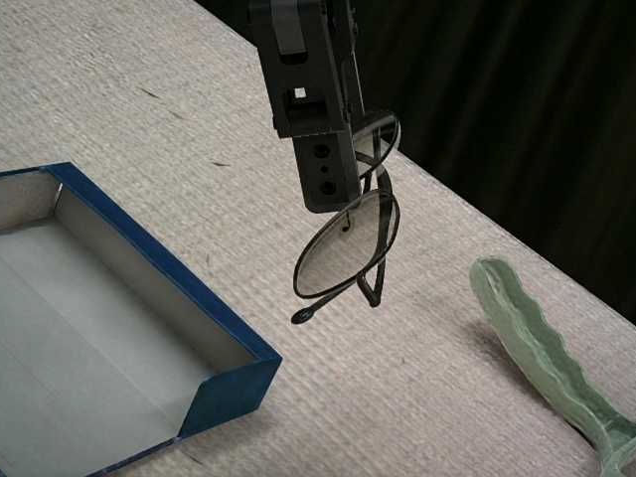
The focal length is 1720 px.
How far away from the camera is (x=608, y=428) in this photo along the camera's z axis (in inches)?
35.02

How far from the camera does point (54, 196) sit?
2.859 feet

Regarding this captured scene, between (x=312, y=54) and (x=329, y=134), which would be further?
(x=329, y=134)

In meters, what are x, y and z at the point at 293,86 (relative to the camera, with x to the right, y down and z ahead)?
(-0.009, -0.053, 0.605)

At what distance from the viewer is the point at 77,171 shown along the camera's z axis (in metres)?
0.862

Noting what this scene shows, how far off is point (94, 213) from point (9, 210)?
42 millimetres

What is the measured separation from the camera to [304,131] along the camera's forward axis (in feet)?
2.031

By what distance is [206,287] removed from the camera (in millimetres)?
820

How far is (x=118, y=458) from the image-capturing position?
29.56 inches

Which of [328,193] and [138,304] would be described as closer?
[328,193]

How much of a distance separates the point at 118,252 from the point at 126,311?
3.4 centimetres

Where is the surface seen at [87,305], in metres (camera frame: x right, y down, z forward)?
(-0.110, 0.032, 0.829)

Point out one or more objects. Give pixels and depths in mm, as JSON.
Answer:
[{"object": "lint roller", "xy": [582, 415], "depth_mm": 884}, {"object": "eyeglasses", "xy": [330, 260], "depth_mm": 624}]

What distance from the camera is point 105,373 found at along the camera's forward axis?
793 millimetres

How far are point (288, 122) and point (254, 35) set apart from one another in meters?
0.042

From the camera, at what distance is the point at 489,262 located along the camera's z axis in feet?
3.009

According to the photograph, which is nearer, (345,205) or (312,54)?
(312,54)

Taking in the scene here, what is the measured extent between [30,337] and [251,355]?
103mm
